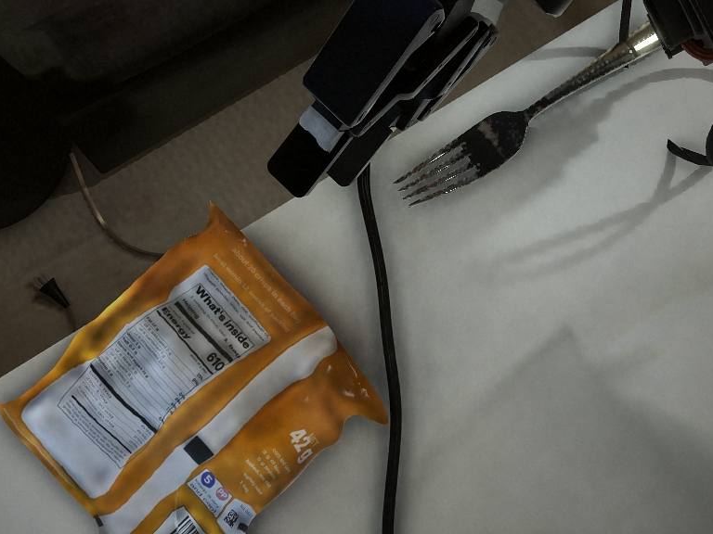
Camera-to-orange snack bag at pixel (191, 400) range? Looks like 16.5 inches.
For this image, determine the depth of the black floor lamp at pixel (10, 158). Somewhere near 47.7 inches.
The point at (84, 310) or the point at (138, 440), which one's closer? The nearer one is the point at (138, 440).
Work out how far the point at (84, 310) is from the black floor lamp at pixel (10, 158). Roughly 9.0 inches.
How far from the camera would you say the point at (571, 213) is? That's 18.7 inches.
